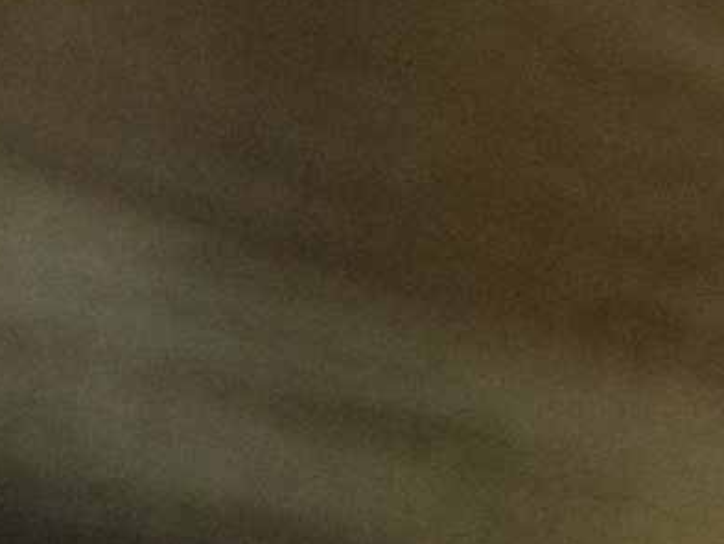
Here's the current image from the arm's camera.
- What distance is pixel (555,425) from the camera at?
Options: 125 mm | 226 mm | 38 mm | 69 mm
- 125 mm
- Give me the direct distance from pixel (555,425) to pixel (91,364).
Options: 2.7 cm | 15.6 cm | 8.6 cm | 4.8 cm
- 4.8 cm
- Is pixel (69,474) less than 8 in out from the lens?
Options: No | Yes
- Yes
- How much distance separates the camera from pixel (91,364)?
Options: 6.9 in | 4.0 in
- 4.0 in
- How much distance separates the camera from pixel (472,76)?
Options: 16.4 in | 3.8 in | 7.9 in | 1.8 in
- 3.8 in
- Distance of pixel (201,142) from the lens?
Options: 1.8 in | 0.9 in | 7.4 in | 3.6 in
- 3.6 in
